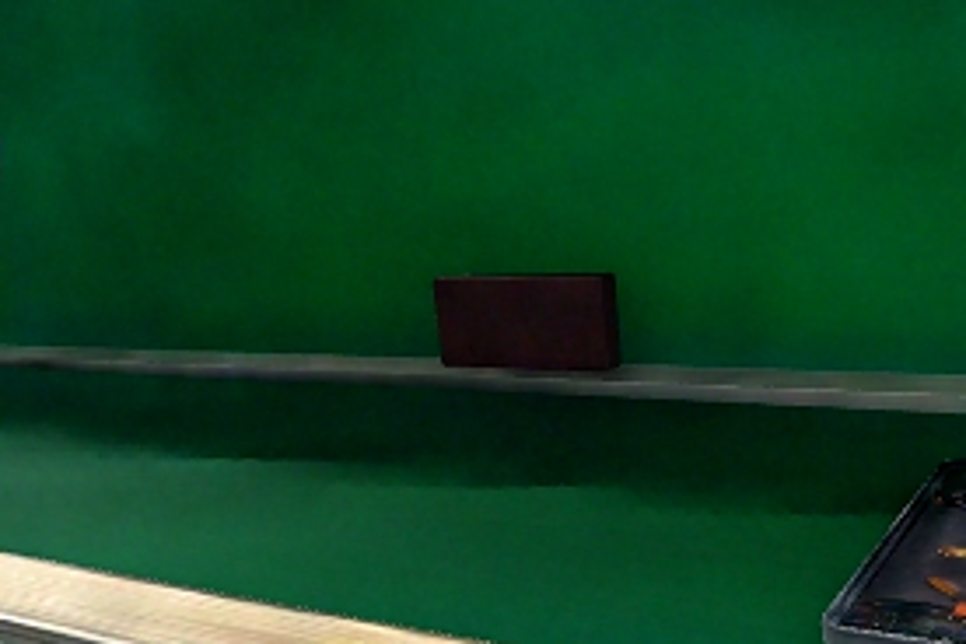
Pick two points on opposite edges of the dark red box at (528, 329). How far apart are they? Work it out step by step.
Real size ≈ 6.3 cm
Opposite edges: (528, 273), (528, 367)
Size in pixels = 367 − 273 = 94 px
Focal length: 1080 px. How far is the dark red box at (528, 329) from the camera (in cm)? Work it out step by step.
Distance = focal length × real size / size in pixels = 1080 × 6.3 / 94 = 72.4 cm
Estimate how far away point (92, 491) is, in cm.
55.0
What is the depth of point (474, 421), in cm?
63.5
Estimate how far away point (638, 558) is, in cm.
40.3
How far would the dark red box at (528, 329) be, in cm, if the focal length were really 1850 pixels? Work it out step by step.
Distance = focal length × real size / size in pixels = 1850 × 6.3 / 94 = 124.0 cm
